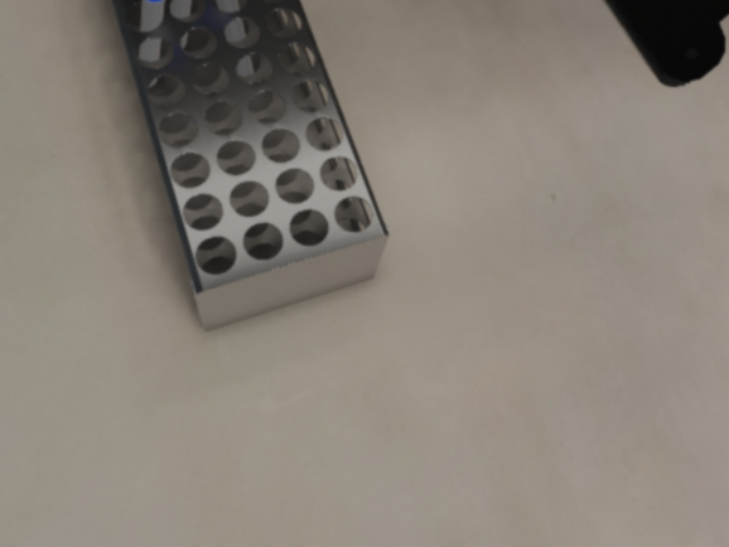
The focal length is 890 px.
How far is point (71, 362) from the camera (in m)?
0.530
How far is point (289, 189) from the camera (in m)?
0.537
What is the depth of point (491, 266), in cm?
59.2
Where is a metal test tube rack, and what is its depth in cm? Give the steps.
Pixel: (269, 255)
Edges: (143, 115), (321, 58)
Span in the image = √((321 - 143)² + (115 - 58)²) = 187 px
Actual span ≈ 10.9 cm
Depth = focal length × actual span / span in the image = 890 × 10.9 / 187 = 51.9 cm
